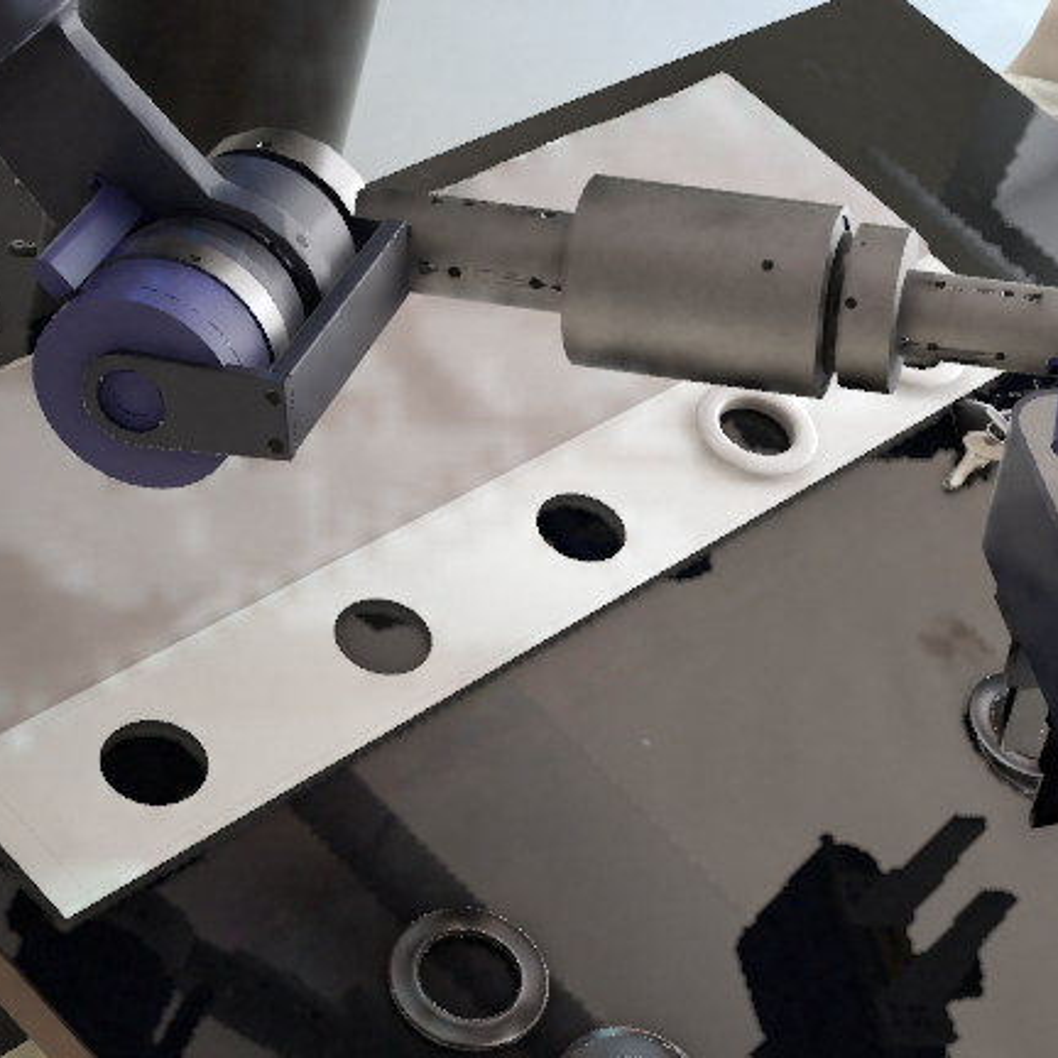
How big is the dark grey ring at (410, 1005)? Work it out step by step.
Actual size ≈ 6.6 cm
Edge pixels: (390, 978), (547, 978)
Apparent size = 547 - 390 = 157 px
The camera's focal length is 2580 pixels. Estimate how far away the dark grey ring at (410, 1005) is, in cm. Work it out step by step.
Distance from the camera = focal length * actual size / apparent size = 2580 * 6.6 / 157 = 108.5 cm
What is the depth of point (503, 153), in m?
1.428
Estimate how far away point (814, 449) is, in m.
1.329
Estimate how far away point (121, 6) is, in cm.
132.5
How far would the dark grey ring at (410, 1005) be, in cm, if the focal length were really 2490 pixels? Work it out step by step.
Distance from the camera = focal length * actual size / apparent size = 2490 * 6.6 / 157 = 104.7 cm
